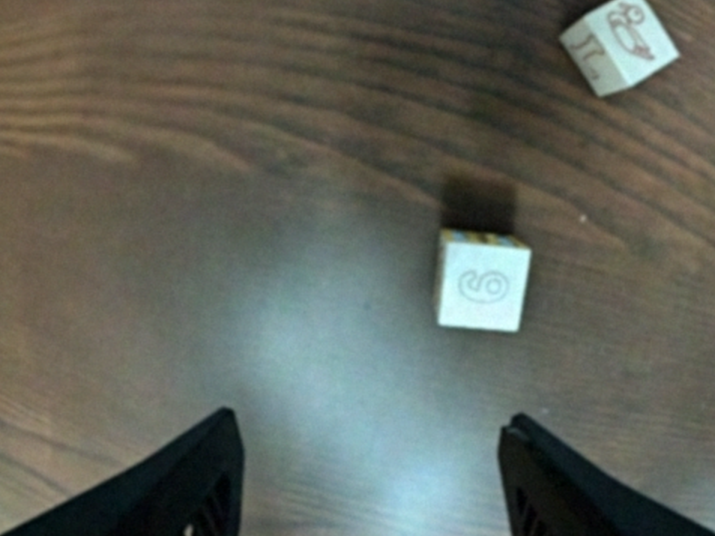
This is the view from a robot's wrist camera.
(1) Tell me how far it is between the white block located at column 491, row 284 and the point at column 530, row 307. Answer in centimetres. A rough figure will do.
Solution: Around 4 centimetres.
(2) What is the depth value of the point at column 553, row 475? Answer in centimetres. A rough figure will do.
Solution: Around 6 centimetres.
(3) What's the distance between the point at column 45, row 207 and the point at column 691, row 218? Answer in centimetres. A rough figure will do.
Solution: Around 32 centimetres.
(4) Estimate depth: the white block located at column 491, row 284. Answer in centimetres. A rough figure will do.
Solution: Around 14 centimetres.
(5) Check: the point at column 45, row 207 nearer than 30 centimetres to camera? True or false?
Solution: True.
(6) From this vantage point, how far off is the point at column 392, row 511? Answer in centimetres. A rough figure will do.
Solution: Around 21 centimetres.
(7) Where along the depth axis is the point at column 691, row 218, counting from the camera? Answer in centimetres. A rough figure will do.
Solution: Around 16 centimetres.
